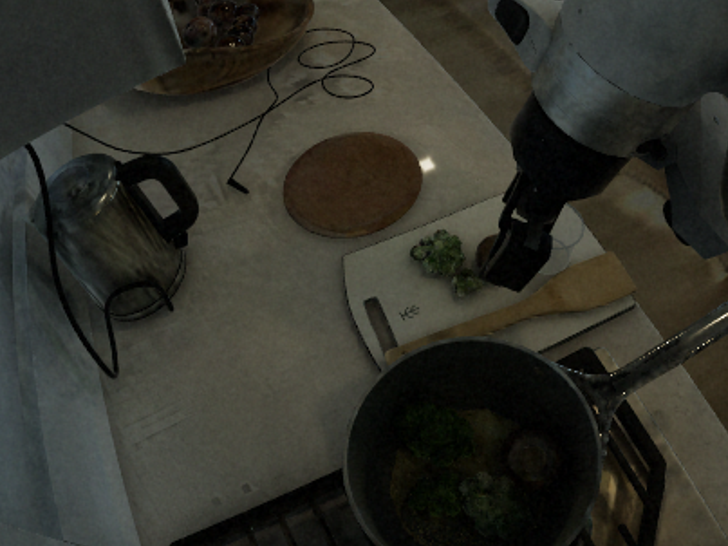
Along the viewing direction, how far away is the dark grey pot seen at x=410, y=376?
It's roughly 49.3 centimeters from the lens.
Please determine how far apart the dark grey pot seen at x=410, y=376 and the wooden spatula seen at x=568, y=290 are.
24.6 centimeters or so.
Need the farther of the round brown trivet seen at x=369, y=178 and the surface at x=103, y=60 from the camera.
The round brown trivet seen at x=369, y=178 lies farther out.
distance from camera to the surface at x=485, y=297?
Estimated at 65.0 centimeters.
